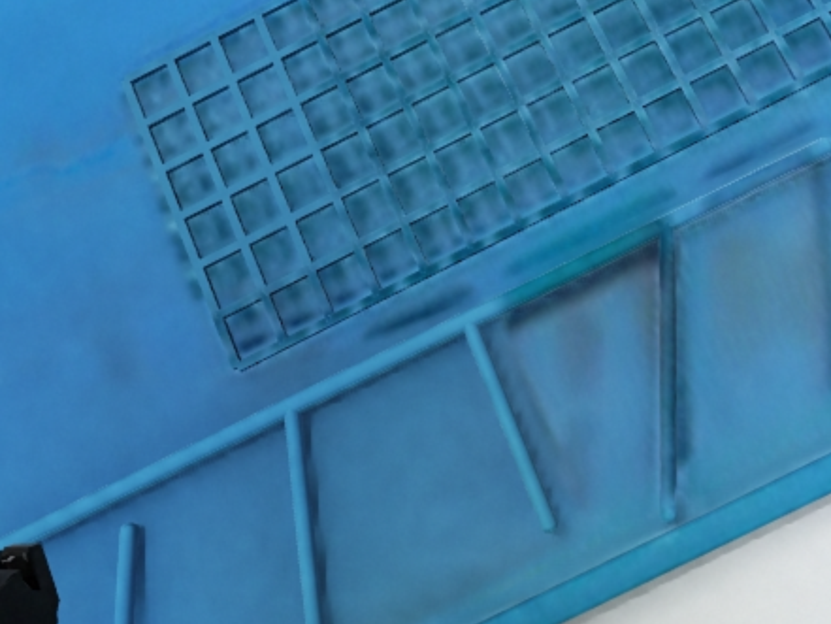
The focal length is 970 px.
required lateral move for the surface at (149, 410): Left.
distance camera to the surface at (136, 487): 15.2 centimeters.
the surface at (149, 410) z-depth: 15.7 centimeters.
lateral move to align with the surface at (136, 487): Left by 5.6 centimeters.
